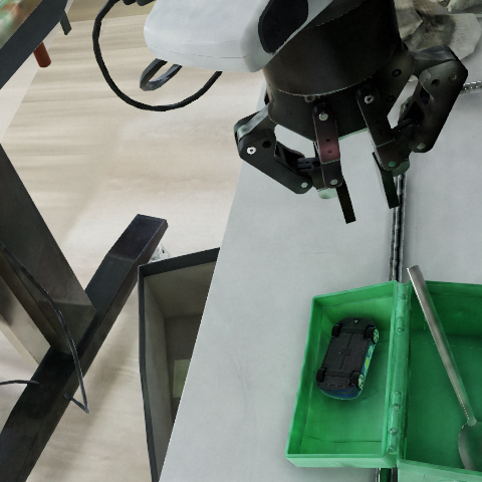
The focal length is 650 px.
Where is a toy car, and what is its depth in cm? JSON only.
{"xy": [351, 373], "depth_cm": 47.6}
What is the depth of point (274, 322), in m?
0.56
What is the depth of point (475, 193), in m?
0.58
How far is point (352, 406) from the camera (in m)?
0.48
